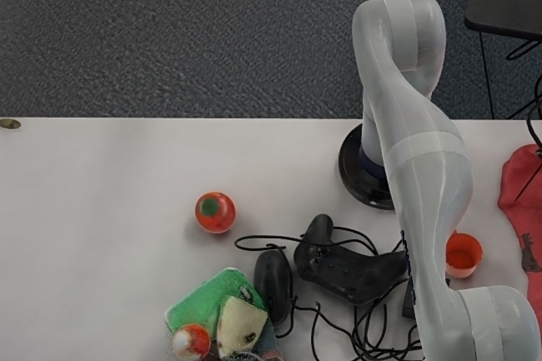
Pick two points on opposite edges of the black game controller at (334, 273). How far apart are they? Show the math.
True span ≈ 14.2 cm
Edge pixels: (296, 269), (396, 280)
Span in pixels = √((396 - 296)² + (280 - 269)²) = 101 px
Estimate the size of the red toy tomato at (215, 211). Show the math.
True span ≈ 6.1 cm
Edge pixels: (215, 191), (215, 233)
Span in pixels = 233 - 191 = 42 px
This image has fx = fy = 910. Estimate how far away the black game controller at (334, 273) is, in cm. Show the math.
Depth = focal length × true span / span in pixels = 910 × 14.2 / 101 = 127.9 cm
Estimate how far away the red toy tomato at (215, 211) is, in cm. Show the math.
Depth = focal length × true span / span in pixels = 910 × 6.1 / 42 = 132.2 cm
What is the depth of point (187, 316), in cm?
120.8
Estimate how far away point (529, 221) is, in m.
1.349
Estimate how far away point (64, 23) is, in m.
2.510
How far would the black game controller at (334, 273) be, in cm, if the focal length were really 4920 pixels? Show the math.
Depth = focal length × true span / span in pixels = 4920 × 14.2 / 101 = 691.7 cm
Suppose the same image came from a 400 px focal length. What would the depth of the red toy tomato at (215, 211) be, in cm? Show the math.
Depth = focal length × true span / span in pixels = 400 × 6.1 / 42 = 58.1 cm
